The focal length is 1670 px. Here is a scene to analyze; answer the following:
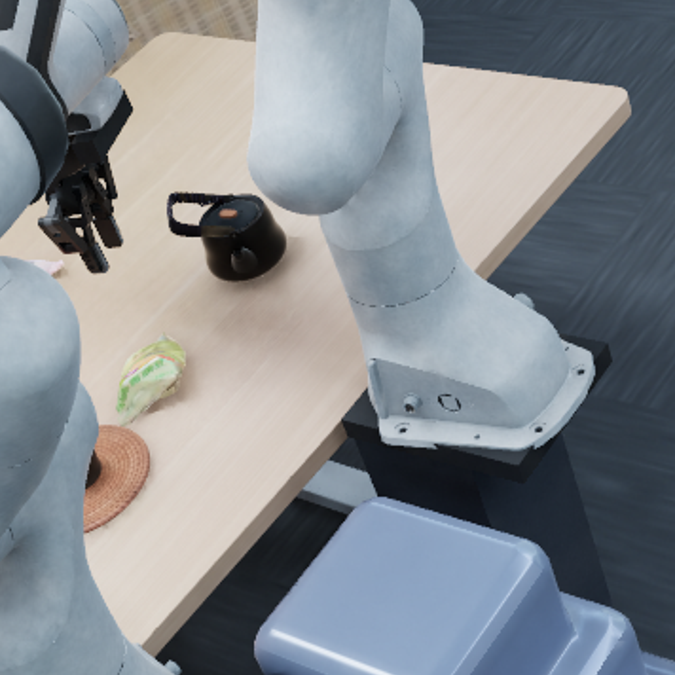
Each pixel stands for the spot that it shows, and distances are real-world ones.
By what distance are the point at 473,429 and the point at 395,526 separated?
0.12m

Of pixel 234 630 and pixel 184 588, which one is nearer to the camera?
pixel 184 588

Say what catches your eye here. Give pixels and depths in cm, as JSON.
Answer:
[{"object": "green snack bag", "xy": [158, 372], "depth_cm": 174.5}, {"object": "black kettle", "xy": [268, 245], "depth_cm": 186.9}]

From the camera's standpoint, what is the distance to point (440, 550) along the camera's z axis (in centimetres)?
146.4

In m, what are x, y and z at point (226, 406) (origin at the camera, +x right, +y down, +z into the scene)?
(-0.115, 0.072, 1.731)

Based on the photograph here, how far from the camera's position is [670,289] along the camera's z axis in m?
2.76

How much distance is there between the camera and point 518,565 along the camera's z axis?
143.0 centimetres

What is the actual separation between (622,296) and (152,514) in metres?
1.34

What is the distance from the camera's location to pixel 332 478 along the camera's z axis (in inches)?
102.68

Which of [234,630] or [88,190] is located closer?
[88,190]

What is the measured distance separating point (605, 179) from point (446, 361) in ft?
5.24

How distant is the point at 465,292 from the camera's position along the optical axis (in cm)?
153.9

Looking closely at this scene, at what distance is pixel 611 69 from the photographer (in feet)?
10.87

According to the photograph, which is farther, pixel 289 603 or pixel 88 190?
pixel 88 190

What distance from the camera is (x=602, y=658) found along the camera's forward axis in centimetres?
148.1

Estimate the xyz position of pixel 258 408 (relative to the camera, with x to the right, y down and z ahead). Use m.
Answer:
(-0.081, 0.073, 1.713)

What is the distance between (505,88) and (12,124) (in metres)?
1.21

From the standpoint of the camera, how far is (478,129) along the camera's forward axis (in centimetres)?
198.4
